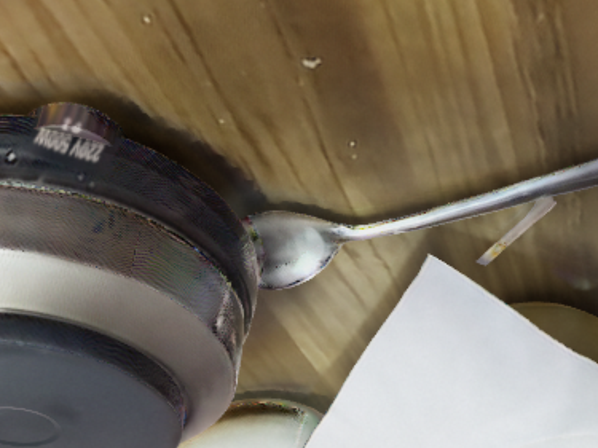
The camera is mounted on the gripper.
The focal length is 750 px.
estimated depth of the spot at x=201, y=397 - 9.8 inches
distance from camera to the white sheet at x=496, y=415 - 10.4 inches
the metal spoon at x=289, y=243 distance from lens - 11.7 inches
